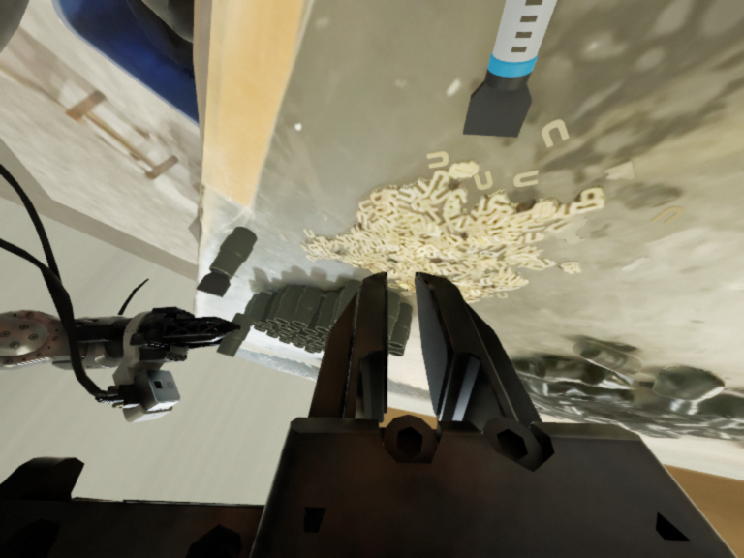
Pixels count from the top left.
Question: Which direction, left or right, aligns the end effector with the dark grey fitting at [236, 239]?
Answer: left

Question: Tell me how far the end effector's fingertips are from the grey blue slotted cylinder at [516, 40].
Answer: 8.7 cm

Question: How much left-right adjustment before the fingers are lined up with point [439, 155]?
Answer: right 2.2 cm

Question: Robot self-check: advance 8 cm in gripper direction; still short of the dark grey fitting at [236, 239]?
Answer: yes

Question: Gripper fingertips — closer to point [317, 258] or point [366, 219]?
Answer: point [366, 219]

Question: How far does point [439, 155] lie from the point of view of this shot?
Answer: 13.4 cm

